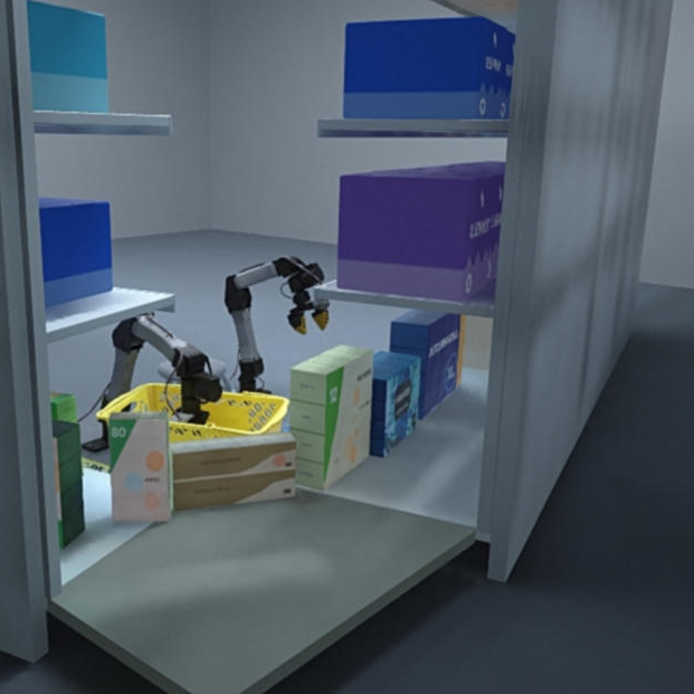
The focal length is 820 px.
Input: Hey, which is nearer the camera, the blue patterned box at <396, 418> or the brown cardboard boxes at <243, 468>?
Output: brown cardboard boxes
Input: Hey, which is nearer the camera, the spot at pixel <630, 495> or the spot at pixel <563, 68>?
Output: spot at pixel <563, 68>
Input: Hey, which is nearer the camera, the spot at pixel <618, 381> or the spot at pixel <16, 320>?
Output: spot at pixel <16, 320>
